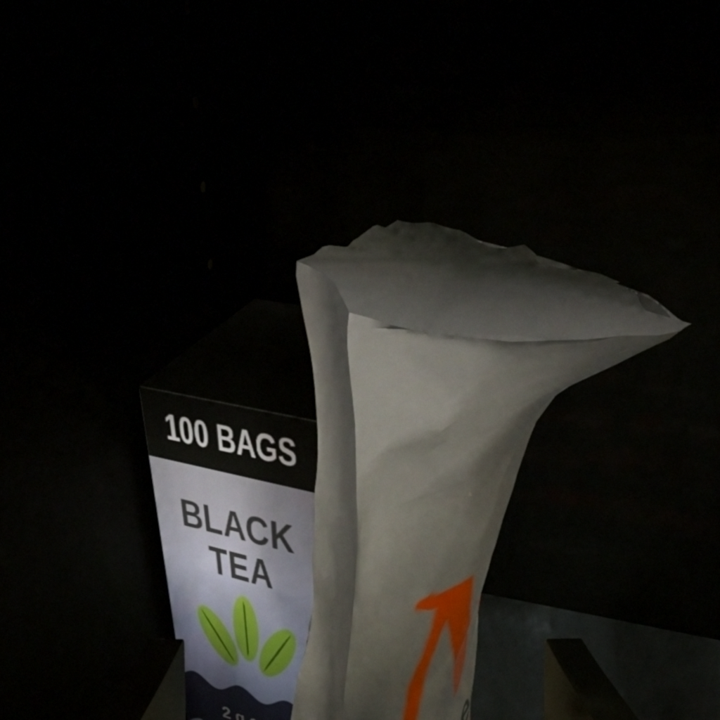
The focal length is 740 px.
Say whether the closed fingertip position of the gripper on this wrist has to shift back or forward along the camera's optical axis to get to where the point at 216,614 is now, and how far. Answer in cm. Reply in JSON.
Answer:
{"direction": "forward", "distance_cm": 13.1}

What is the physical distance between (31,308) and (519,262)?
0.446 feet

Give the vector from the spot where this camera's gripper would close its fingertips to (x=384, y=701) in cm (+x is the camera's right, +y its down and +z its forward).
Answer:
(0.3, -0.6, -3.2)

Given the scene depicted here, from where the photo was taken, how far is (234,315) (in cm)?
31.1

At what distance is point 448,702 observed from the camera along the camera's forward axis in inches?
5.80

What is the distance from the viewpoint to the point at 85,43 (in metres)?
0.216

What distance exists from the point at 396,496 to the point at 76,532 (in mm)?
171

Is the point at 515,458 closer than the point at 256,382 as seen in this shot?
Yes

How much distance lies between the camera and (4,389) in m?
0.201

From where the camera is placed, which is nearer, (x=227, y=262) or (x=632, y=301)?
(x=632, y=301)

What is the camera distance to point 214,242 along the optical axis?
312 mm

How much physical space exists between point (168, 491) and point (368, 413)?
0.191 meters

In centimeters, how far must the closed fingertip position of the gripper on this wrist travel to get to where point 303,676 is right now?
2.8

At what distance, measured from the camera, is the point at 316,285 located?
0.109m

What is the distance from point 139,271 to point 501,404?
0.628 feet

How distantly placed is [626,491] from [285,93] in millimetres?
239

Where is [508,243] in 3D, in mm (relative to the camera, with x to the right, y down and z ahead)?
(63, -50, 317)

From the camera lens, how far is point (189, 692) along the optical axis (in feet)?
1.053

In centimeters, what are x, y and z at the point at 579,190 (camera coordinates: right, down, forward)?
(8.8, -6.8, 30.0)

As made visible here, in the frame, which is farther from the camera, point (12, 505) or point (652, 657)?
point (652, 657)

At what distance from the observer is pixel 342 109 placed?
12.28 inches

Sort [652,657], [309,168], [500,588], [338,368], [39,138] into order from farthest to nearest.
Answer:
[500,588] > [652,657] > [309,168] > [39,138] > [338,368]

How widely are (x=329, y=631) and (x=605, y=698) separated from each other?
0.048 meters

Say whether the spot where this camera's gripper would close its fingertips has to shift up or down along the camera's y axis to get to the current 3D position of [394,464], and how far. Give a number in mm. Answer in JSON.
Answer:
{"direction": "up", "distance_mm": 50}

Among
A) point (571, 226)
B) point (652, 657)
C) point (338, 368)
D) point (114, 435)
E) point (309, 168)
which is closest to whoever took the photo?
point (338, 368)

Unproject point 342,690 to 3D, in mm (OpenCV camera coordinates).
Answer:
(-3, 53, 121)

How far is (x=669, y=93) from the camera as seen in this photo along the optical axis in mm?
276
